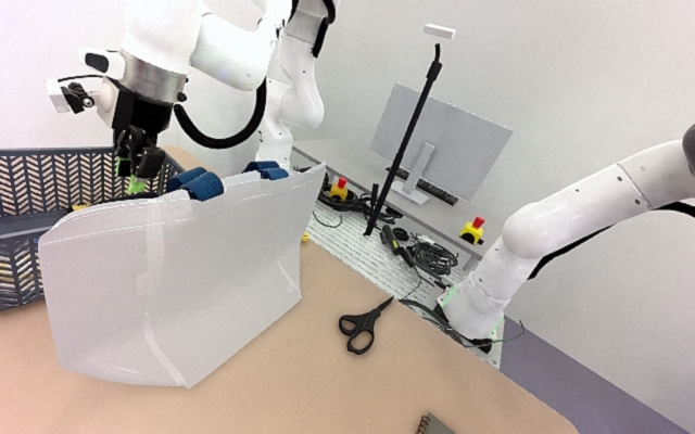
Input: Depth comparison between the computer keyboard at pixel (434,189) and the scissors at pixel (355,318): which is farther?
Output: the computer keyboard
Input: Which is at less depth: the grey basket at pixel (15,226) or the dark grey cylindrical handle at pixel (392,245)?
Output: the grey basket
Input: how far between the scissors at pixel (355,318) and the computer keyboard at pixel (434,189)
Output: 120.4 centimeters
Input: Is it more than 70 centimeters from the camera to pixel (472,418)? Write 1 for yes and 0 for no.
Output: 0
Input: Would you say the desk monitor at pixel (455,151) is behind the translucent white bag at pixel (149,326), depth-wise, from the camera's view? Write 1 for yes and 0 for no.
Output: 1
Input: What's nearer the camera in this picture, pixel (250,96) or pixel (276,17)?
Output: pixel (276,17)
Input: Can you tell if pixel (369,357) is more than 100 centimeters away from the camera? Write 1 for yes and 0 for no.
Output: 0
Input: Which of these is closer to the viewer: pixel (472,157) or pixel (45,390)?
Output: pixel (45,390)
